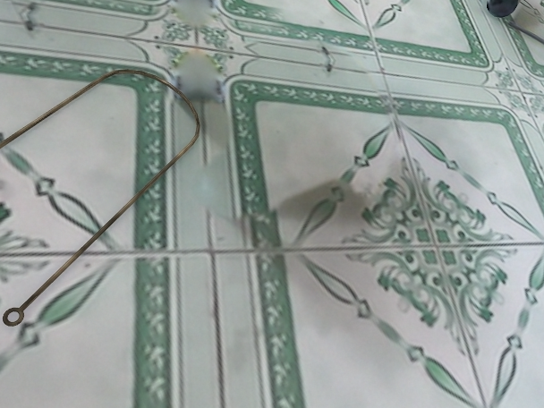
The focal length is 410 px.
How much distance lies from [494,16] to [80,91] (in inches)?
32.34

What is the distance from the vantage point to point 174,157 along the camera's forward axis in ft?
1.577

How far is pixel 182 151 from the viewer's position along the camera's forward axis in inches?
19.18

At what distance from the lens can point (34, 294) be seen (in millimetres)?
378

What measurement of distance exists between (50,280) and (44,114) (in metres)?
0.192

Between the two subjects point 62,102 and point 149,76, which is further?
point 149,76

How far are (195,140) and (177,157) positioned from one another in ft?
0.113

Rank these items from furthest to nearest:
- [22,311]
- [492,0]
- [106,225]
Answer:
[492,0], [106,225], [22,311]

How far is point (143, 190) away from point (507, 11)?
81.7 cm

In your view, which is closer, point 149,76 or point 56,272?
point 56,272

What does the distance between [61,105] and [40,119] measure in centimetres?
2.9

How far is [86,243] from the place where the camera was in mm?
410

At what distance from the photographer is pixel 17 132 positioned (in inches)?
17.26

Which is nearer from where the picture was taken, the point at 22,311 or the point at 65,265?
the point at 22,311

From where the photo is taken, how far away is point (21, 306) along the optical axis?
371 millimetres

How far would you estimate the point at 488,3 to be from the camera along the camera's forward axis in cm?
83.3

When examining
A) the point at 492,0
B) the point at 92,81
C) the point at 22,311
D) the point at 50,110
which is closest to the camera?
the point at 22,311

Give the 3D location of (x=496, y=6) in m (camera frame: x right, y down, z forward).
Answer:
(0.461, -0.405, 0.830)

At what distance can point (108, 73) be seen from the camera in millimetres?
504

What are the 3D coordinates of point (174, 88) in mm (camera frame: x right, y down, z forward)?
(-124, -149, 523)

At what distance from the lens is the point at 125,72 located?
0.514 m

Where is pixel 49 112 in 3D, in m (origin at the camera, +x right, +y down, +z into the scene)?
(-0.249, -0.103, 0.459)
